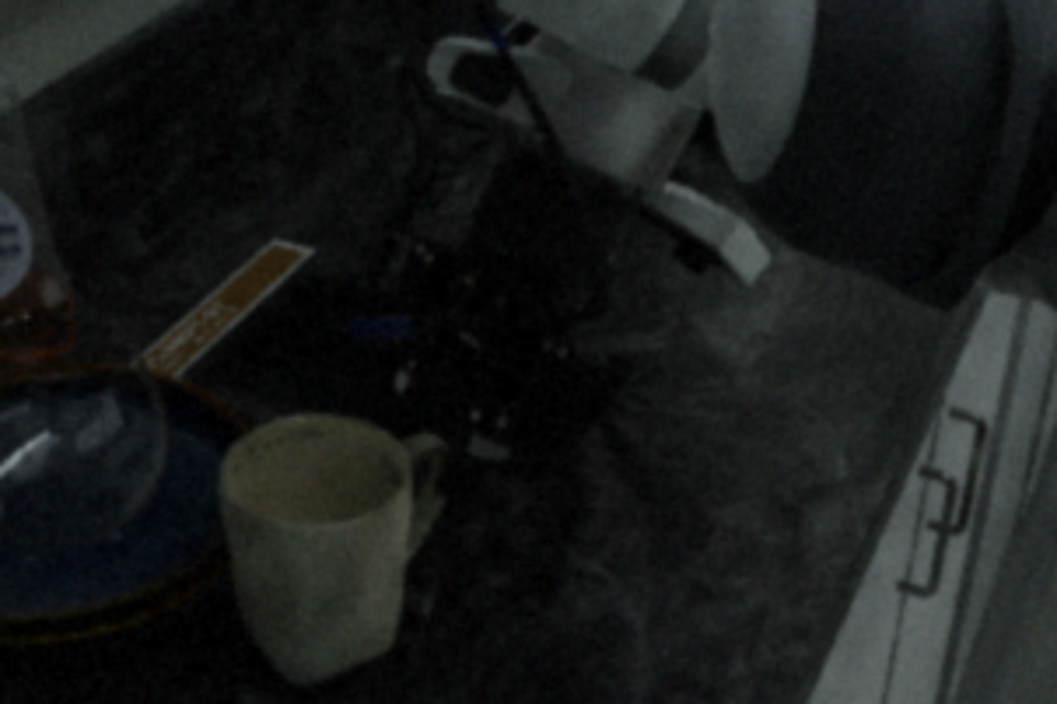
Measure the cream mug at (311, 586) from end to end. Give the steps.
Actual size ≈ 13.4 cm
Edges: (292, 682), (347, 417)
Apparent size = √((347 − 292)² + (682 − 417)²) = 271 px
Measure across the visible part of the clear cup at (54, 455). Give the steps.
Actual size ≈ 12.9 cm
Edges: (54, 311), (54, 549)
Apparent size = 549 − 311 = 238 px
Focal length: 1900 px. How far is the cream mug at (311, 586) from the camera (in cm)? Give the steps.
Distance = focal length × actual size / apparent size = 1900 × 13.4 / 271 = 93.9 cm
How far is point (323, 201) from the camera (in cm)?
138.3
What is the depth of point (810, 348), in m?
1.24
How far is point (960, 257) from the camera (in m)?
0.40
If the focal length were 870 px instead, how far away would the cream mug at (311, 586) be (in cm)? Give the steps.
Distance = focal length × actual size / apparent size = 870 × 13.4 / 271 = 43.0 cm
